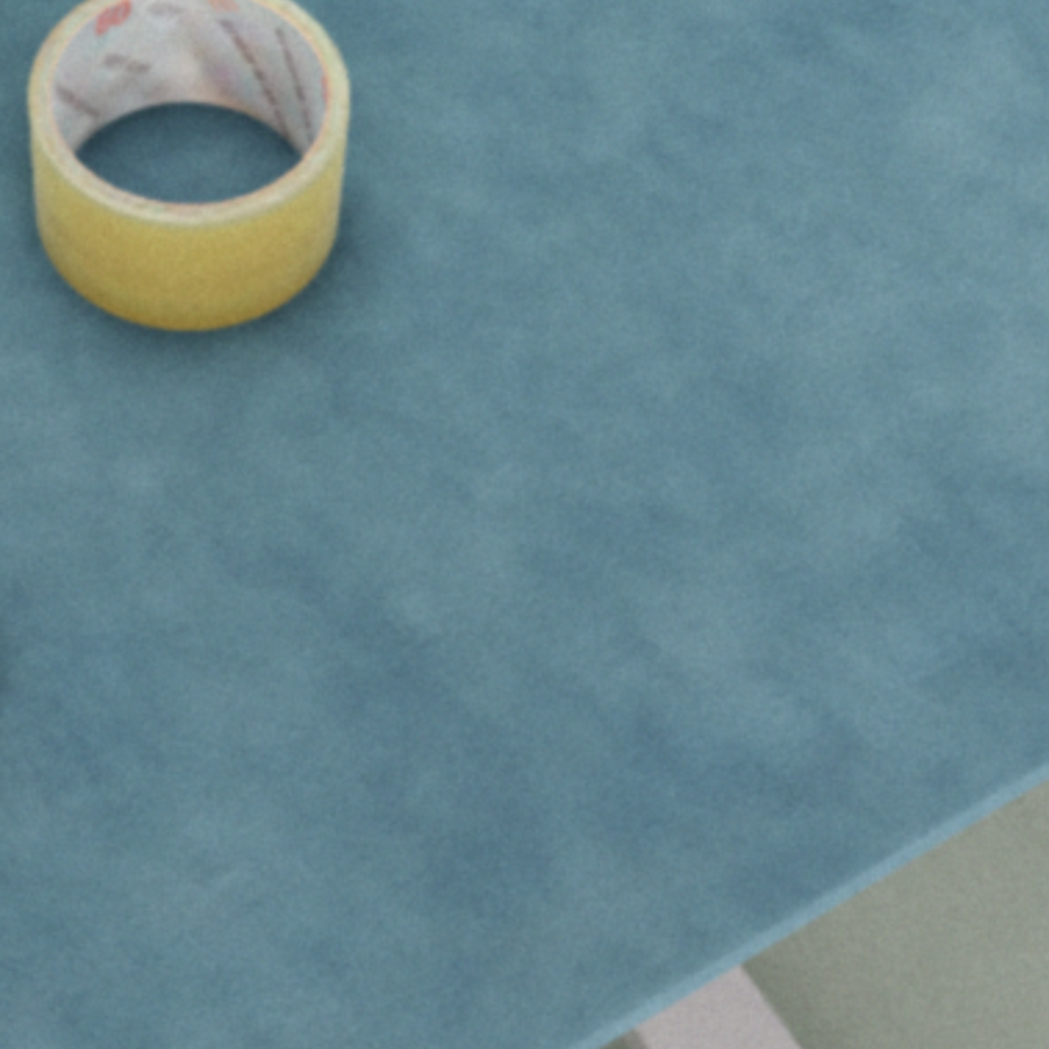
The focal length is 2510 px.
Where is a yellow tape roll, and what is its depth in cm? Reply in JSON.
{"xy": [98, 56], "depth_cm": 73.0}
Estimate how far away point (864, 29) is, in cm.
78.6
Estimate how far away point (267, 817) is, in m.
0.636
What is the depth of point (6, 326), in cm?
71.8
